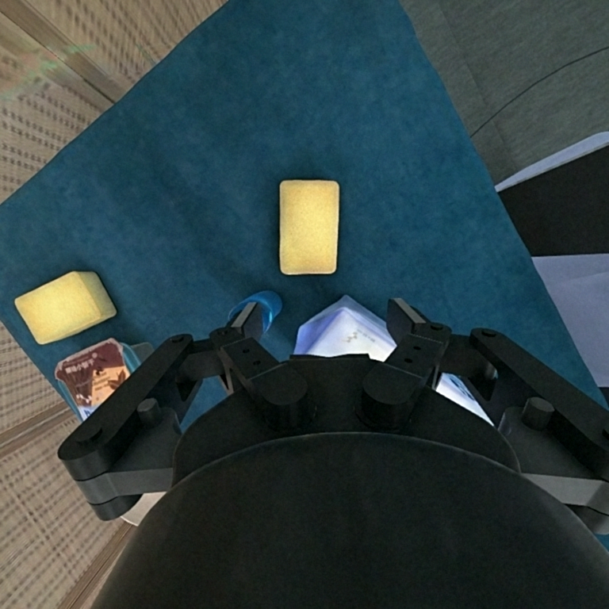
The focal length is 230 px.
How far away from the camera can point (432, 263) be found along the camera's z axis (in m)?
0.303

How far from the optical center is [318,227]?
0.275 metres

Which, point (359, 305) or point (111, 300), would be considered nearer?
point (359, 305)

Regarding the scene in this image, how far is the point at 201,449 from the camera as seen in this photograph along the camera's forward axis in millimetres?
54

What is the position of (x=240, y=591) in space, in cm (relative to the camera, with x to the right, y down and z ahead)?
(-0.5, 2.1, 1.7)

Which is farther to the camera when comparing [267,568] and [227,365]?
[227,365]

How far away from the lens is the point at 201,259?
1.058 ft

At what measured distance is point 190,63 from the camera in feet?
0.930

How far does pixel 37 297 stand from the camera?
313 millimetres

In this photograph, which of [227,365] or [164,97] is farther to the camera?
[164,97]

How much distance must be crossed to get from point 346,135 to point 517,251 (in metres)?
0.265

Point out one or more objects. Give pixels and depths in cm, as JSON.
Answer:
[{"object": "yellow sponge", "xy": [81, 298], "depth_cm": 30.9}]

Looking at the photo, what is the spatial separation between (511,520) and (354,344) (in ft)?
0.715

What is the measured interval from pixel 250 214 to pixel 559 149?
4.451ft

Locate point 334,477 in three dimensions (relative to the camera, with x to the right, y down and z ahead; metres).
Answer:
(0.003, 0.017, 0.023)

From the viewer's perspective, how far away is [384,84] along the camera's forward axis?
0.274 metres

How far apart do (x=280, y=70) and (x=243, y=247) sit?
217mm

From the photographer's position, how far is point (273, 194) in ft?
0.991
